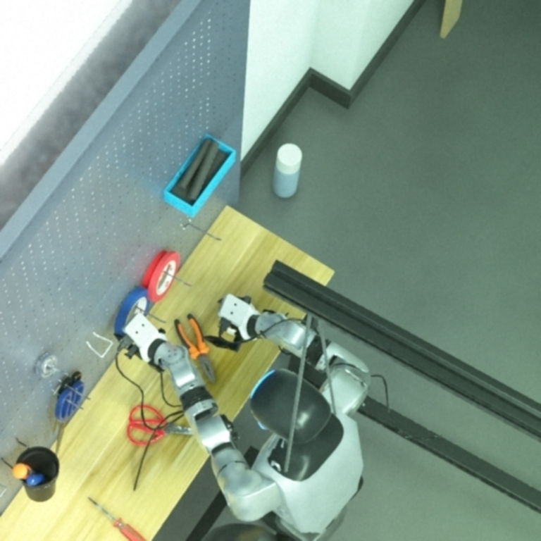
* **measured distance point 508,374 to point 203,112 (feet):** 4.9
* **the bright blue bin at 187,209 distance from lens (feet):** 11.0
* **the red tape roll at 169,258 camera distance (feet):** 11.7
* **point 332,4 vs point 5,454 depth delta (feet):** 3.2
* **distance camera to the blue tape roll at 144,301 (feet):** 11.7
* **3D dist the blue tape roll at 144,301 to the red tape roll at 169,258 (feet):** 0.3
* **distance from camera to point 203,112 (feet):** 10.8
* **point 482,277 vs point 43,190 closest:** point 43,190
